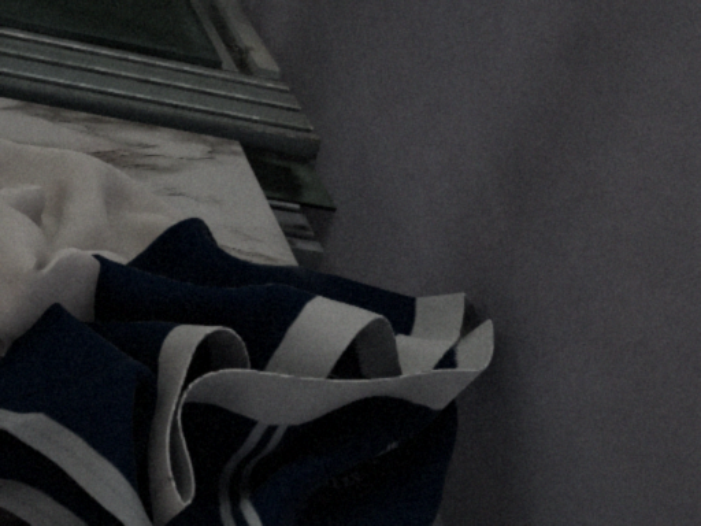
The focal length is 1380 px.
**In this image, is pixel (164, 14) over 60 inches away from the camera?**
no

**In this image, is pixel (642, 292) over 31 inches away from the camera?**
no

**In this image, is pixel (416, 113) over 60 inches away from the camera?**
no

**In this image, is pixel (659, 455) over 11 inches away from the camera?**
yes

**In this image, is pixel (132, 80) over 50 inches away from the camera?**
no

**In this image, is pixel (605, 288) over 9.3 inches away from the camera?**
yes

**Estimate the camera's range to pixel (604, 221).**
17.6 inches

